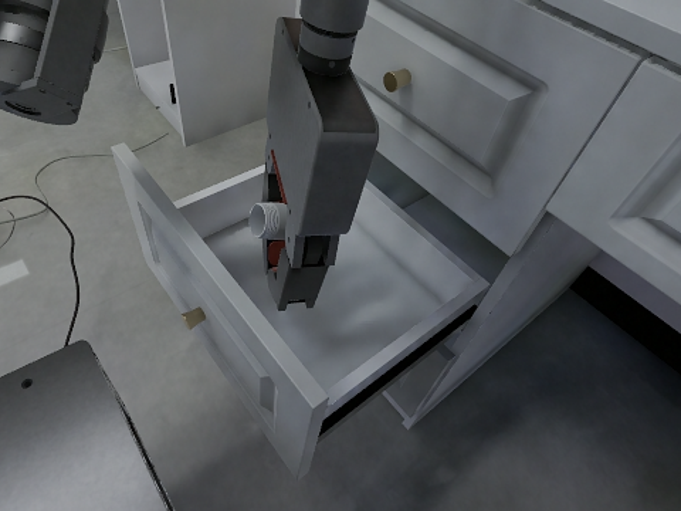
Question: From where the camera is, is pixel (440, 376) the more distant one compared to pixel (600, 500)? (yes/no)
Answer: No.

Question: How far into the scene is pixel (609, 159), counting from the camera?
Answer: About 0.366 m.

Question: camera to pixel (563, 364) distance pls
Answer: About 1.021 m.

